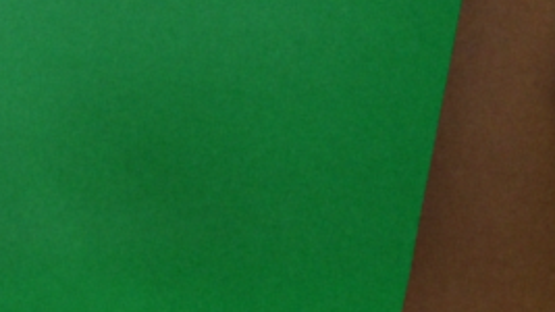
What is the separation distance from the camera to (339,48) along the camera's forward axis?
10.4 cm

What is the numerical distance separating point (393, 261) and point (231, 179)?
0.76 inches

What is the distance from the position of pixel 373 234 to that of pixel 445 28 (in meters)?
0.023

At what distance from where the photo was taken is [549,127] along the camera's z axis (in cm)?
11.5

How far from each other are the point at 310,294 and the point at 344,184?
0.014 m

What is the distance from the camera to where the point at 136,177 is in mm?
110

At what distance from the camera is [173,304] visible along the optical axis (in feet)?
0.394

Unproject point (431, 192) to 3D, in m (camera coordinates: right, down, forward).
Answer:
(0.015, 0.004, 0.118)

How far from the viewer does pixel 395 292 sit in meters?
0.121

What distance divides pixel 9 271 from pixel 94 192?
13 mm

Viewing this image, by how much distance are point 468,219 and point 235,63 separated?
32mm

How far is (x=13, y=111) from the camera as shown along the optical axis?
0.105 meters

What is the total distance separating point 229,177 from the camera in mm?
111

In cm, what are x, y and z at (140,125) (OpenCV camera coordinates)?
(-1.3, -0.3, 10.7)

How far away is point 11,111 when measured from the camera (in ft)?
0.343

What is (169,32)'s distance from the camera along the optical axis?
0.101 meters

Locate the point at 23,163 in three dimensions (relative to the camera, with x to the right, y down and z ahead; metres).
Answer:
(-0.024, 0.001, 0.108)
